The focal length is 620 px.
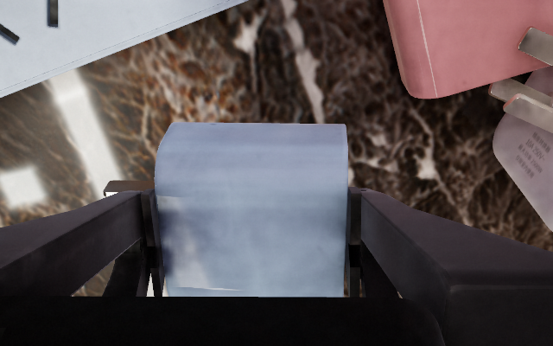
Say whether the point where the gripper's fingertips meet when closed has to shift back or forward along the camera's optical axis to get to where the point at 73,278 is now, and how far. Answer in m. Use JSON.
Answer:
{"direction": "back", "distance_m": 0.055}

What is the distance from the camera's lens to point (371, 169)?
20.3 cm

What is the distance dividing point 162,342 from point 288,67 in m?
0.134

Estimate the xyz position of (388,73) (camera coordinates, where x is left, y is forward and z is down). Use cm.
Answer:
(-3.4, 18.8, -3.0)

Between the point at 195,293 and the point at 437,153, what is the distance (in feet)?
0.311

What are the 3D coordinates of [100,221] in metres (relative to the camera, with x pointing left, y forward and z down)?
(0.030, 0.107, 0.008)

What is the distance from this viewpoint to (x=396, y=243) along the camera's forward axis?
9.6 centimetres

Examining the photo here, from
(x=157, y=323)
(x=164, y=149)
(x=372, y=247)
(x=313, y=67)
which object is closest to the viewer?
(x=157, y=323)

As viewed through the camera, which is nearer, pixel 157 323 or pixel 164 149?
pixel 157 323

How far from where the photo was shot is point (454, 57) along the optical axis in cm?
15.7

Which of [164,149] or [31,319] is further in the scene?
[164,149]

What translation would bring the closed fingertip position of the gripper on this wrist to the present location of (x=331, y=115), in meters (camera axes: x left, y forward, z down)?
(-0.022, 0.044, -0.027)

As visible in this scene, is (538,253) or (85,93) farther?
(85,93)

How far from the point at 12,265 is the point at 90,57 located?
9.0cm

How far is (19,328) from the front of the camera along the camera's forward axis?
64mm

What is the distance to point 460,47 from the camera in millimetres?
156

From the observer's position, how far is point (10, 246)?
8.4 centimetres

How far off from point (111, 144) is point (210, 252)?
72 millimetres

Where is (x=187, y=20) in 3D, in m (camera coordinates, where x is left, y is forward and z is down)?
(0.022, 0.151, -0.037)

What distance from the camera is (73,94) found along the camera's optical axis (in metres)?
0.189

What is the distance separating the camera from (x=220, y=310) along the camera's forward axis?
0.218ft

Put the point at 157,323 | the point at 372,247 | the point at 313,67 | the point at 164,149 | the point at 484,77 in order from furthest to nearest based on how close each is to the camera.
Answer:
the point at 313,67
the point at 484,77
the point at 164,149
the point at 372,247
the point at 157,323

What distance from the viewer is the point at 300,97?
0.626 ft

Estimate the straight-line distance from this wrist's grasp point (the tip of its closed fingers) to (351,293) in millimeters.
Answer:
30

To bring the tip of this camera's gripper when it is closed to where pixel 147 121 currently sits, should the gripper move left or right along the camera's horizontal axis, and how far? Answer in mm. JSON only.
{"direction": "left", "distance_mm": 35}

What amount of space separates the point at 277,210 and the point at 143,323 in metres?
0.073
